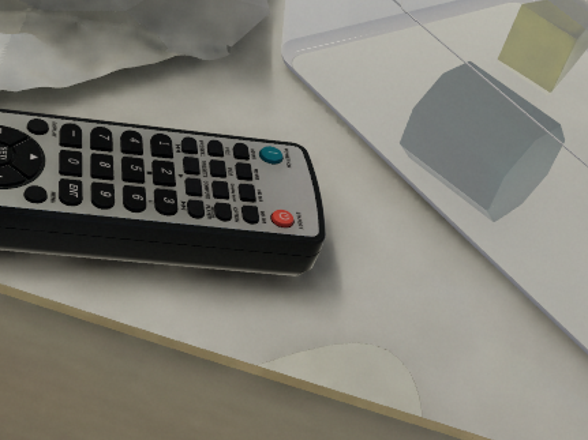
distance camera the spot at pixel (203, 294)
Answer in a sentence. In this image, the depth of the spot at pixel (203, 294) is roughly 384 mm.
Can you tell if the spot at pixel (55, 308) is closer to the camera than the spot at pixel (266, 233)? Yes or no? Yes
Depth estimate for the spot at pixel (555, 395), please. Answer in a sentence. From where the picture was taken, the spot at pixel (555, 395) is about 391 mm away.
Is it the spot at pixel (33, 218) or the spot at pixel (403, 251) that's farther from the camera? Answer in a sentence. Between the spot at pixel (33, 218) and the spot at pixel (403, 251), the object deeper in the scene is the spot at pixel (403, 251).
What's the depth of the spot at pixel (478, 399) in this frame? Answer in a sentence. The camera sees the spot at pixel (478, 399) at a depth of 381 mm.
